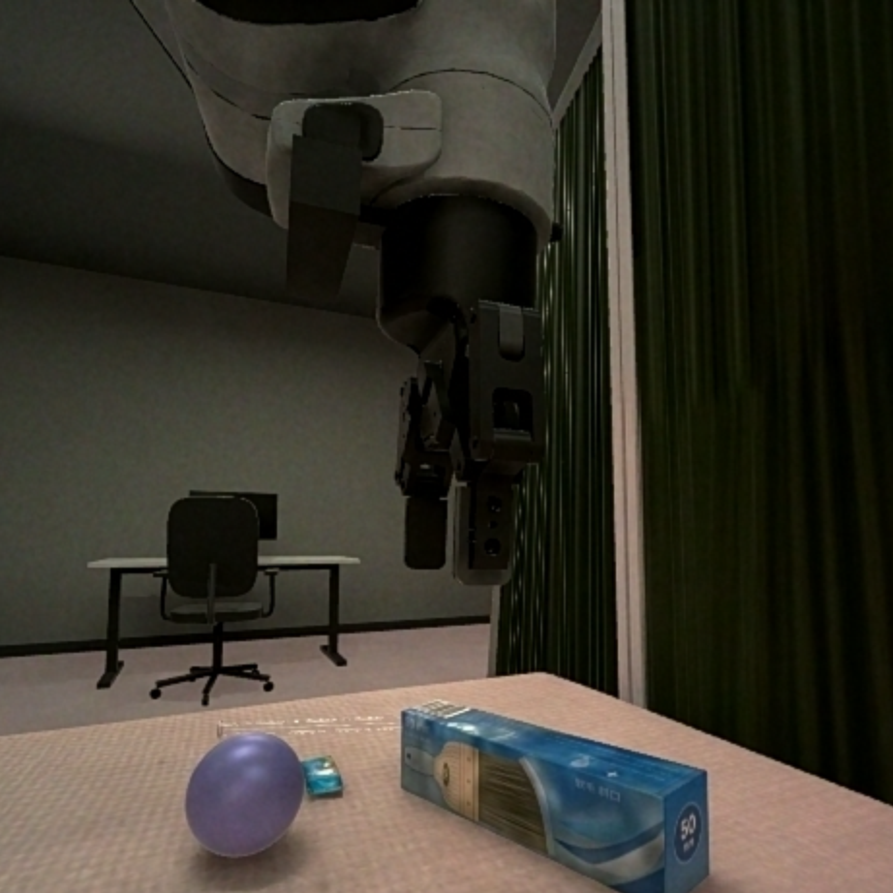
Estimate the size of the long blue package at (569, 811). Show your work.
True size ≈ 20.3 cm
Edges: (400, 766), (708, 848)
Apparent size = √((708 − 400)² + (848 − 766)²) = 319 px
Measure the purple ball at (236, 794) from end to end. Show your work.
True size ≈ 6.1 cm
Edges: (186, 794), (303, 794)
Apparent size = 303 − 186 = 117 px
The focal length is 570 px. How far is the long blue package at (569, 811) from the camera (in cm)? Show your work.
Distance = focal length × true size / apparent size = 570 × 20.3 / 319 = 36.3 cm
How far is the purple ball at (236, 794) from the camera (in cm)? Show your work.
Distance = focal length × true size / apparent size = 570 × 6.1 / 117 = 29.7 cm
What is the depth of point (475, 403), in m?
0.202
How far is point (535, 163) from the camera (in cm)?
24.8
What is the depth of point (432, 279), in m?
0.237
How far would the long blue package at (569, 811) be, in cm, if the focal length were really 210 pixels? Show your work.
Distance = focal length × true size / apparent size = 210 × 20.3 / 319 = 13.4 cm
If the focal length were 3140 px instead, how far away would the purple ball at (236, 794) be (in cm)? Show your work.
Distance = focal length × true size / apparent size = 3140 × 6.1 / 117 = 163.7 cm
